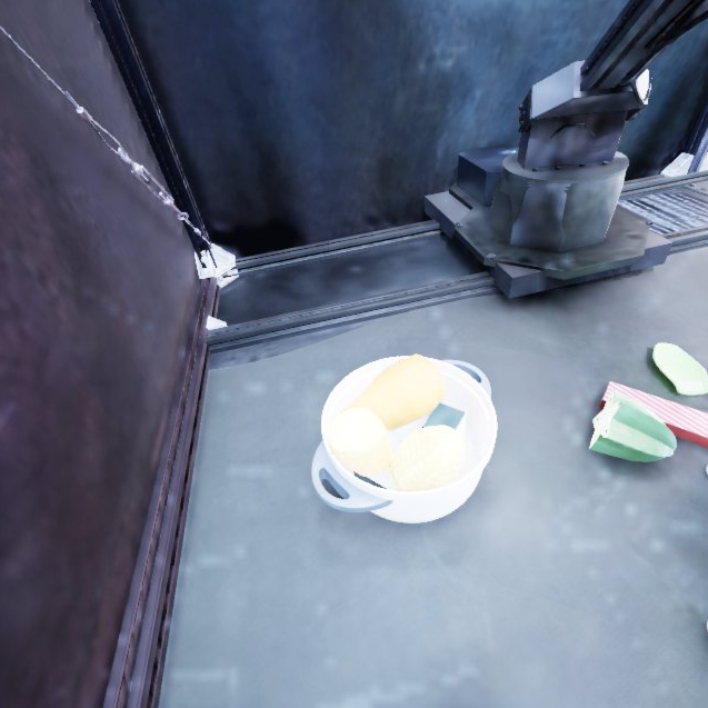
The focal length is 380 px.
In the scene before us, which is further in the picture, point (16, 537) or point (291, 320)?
point (291, 320)

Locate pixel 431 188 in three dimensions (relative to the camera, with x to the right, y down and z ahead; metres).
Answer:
(0.127, -0.272, 0.621)

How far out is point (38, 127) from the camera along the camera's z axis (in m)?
0.247

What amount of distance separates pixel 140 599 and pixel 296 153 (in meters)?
0.491

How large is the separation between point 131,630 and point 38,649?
0.054 metres

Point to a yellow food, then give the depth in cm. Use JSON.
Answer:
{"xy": [430, 470], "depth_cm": 21.1}

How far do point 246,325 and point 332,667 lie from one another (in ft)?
1.045

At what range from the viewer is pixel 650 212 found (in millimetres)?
548

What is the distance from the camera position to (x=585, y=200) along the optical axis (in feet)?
1.249

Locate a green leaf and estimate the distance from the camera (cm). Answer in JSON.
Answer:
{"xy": [669, 354], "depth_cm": 33.4}

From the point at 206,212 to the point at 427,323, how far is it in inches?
13.25

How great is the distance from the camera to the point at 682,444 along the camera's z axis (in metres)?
0.276

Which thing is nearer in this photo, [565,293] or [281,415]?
[281,415]

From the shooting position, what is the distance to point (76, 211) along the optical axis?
269 millimetres

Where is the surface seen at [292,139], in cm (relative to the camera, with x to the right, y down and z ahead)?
(-7.8, -27.3, 48.0)

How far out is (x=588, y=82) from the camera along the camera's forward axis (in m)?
0.312

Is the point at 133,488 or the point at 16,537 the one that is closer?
the point at 16,537

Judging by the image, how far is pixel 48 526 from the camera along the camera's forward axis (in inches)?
7.36

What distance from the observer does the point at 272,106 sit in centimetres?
44.9
